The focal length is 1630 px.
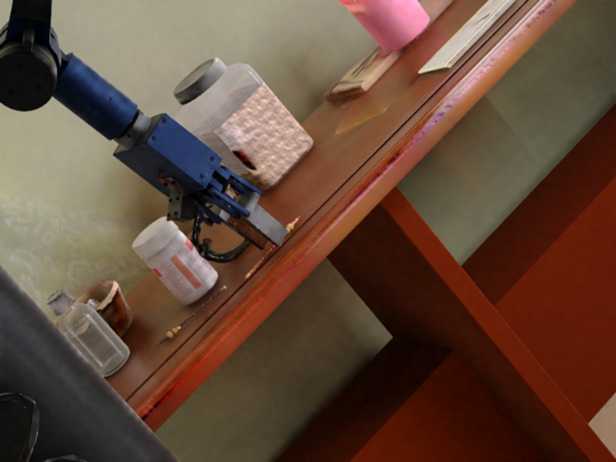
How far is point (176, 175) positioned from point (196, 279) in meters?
0.158

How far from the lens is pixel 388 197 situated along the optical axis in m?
1.861

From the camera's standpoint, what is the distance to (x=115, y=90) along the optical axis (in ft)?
5.514

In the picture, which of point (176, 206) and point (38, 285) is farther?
point (38, 285)

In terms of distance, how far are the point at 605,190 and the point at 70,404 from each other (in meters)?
1.177

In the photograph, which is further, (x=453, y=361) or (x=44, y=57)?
(x=453, y=361)

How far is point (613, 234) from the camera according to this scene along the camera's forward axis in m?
2.129

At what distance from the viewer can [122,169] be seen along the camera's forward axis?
208.0 centimetres

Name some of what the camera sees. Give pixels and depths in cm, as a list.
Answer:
- white notepad (458, 45): 191.9 cm
- black coiled cable (233, 253): 184.6 cm
- round white pill bottle (188, 274): 181.2 cm

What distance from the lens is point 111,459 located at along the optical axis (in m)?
1.103

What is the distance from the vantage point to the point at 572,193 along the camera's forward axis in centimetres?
217.8

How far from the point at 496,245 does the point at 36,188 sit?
24.49 inches

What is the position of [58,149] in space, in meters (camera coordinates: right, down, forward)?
(-0.312, -0.102, 2.046)

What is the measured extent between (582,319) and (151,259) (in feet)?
2.018

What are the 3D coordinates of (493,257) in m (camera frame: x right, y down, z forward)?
(0.248, 0.036, 2.182)

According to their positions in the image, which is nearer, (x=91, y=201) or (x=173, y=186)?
(x=173, y=186)

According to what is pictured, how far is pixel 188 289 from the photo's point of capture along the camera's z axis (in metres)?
1.817

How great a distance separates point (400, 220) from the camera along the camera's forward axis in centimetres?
186.8
